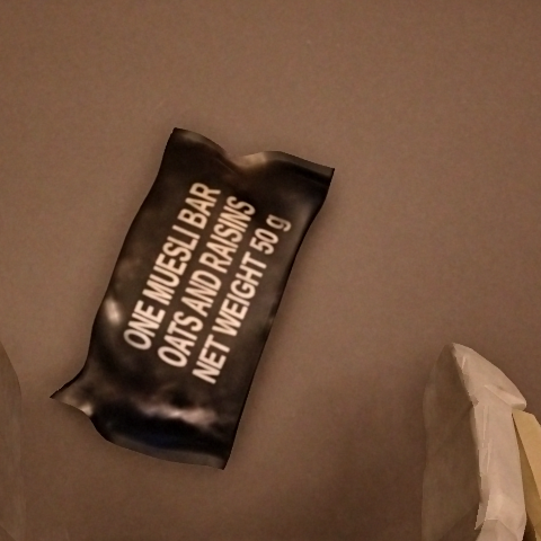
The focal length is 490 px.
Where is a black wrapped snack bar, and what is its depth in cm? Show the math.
Location: (185, 365)
Endpoints: (131, 449), (241, 155)
Size in pixels = √((241 - 131)² + (449 - 155)²) = 314 px
Physical size ≈ 11.4 cm
Distance = focal length · physical size / size in pixels = 490 · 11.4 / 314 = 17.8 cm
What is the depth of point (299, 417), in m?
0.17
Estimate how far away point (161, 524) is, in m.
0.17
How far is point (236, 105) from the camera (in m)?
0.19
